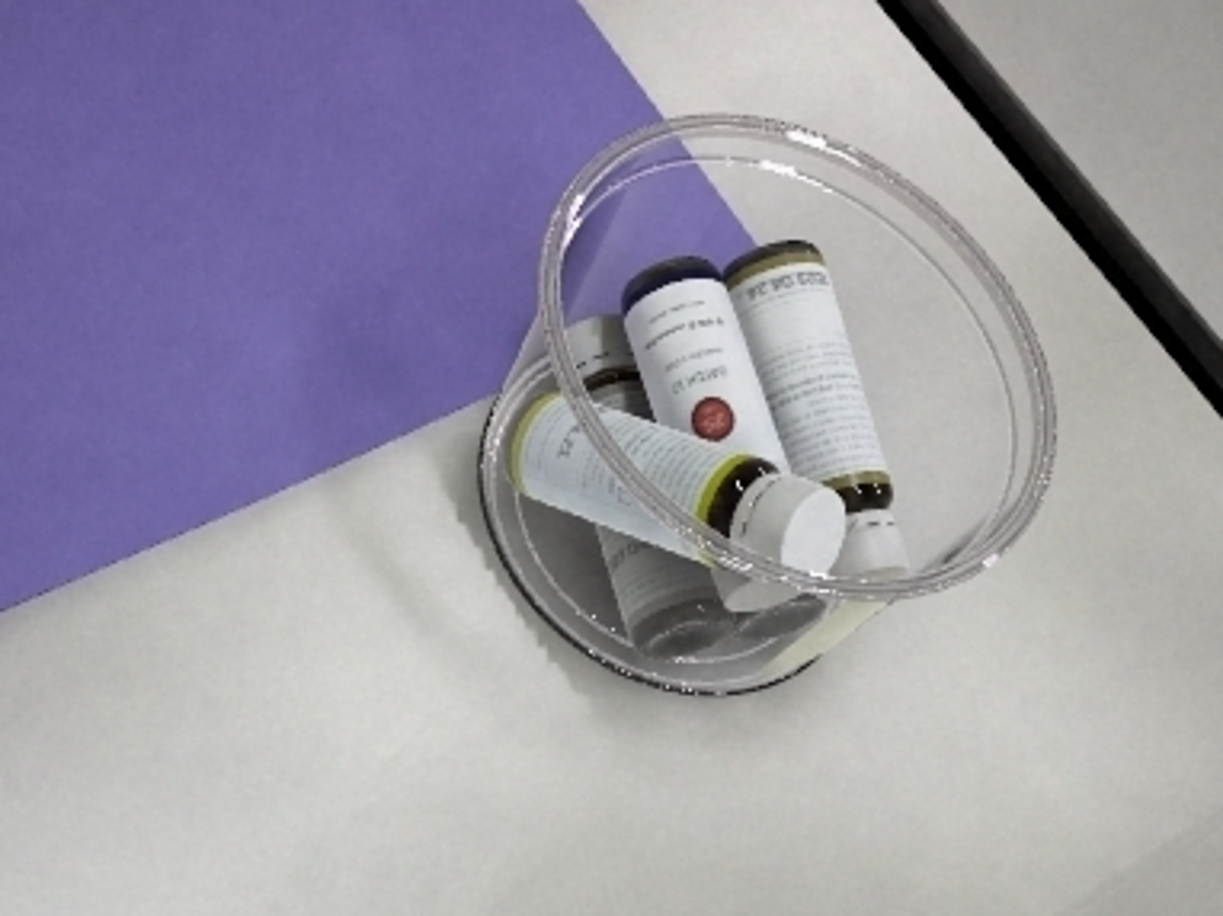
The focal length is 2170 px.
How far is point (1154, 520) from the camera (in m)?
0.557
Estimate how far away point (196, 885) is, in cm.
43.4
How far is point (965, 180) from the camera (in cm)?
58.6
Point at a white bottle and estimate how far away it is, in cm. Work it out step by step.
Pixel: (814, 341)
Opposite edges: (765, 247), (853, 512)
Size in pixels = √((853 − 765)² + (512 − 247)²) = 279 px
True size ≈ 6.3 cm
Distance from the camera = focal length × true size ÷ size in pixels = 2170 × 6.3 ÷ 279 = 49.0 cm
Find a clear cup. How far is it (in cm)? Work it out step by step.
Pixel: (561, 491)
Opposite edges: (487, 529), (986, 251)
Size in pixels = √((986 − 487)² + (529 − 251)²) = 571 px
True size ≈ 12.4 cm
Distance from the camera = focal length × true size ÷ size in pixels = 2170 × 12.4 ÷ 571 = 47.1 cm
